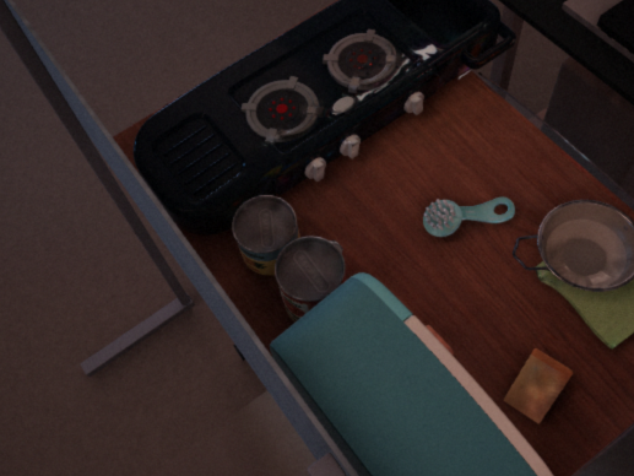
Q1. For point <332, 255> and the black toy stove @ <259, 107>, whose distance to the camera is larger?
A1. the black toy stove @ <259, 107>

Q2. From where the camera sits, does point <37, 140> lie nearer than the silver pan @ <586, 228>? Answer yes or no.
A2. no

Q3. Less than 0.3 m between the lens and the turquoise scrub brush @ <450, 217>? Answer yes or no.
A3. no

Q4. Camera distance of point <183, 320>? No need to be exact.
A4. approximately 1.5 m

